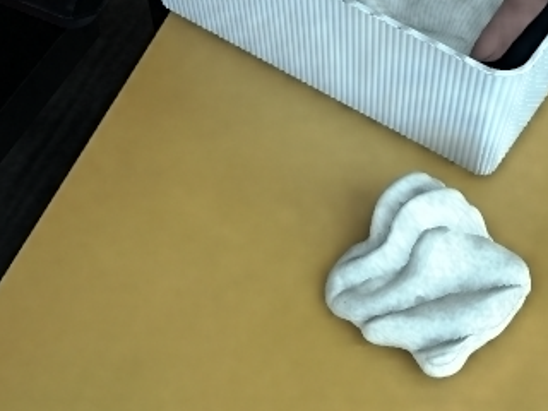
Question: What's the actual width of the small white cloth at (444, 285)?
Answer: Roughly 5.1 inches

